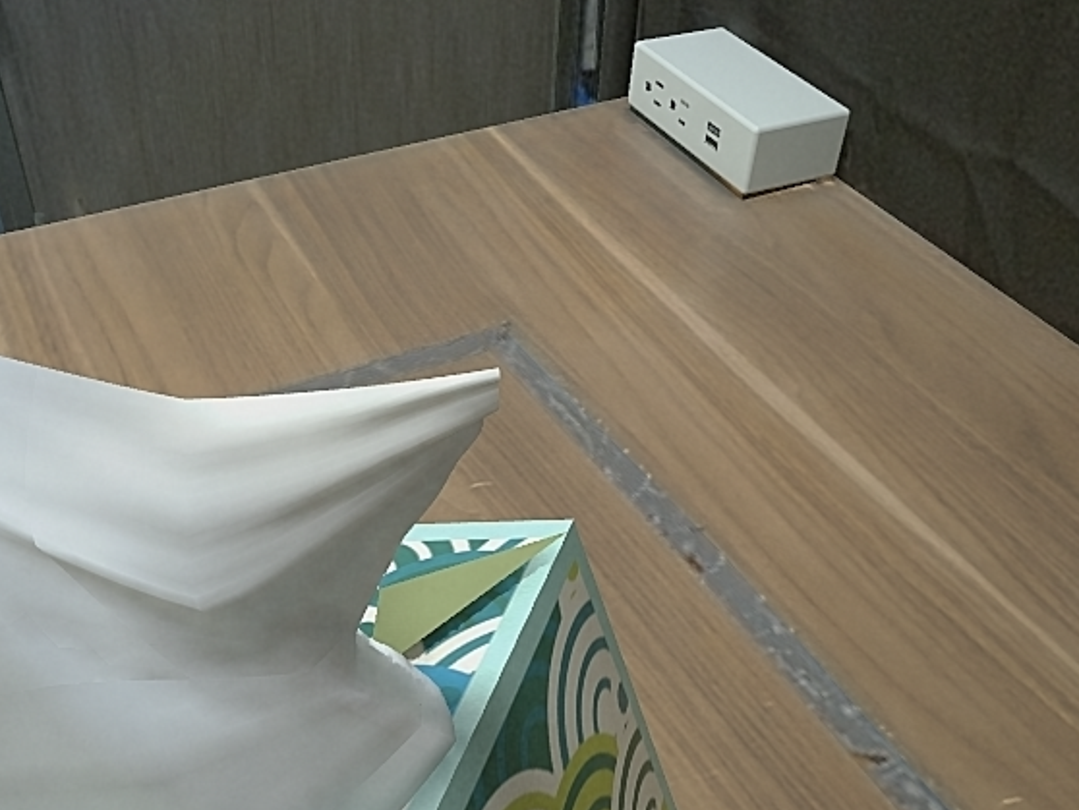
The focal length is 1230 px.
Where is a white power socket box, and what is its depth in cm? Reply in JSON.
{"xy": [745, 147], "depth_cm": 74.4}
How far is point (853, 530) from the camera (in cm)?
55.0
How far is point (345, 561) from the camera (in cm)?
13.1
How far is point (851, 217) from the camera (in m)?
0.750
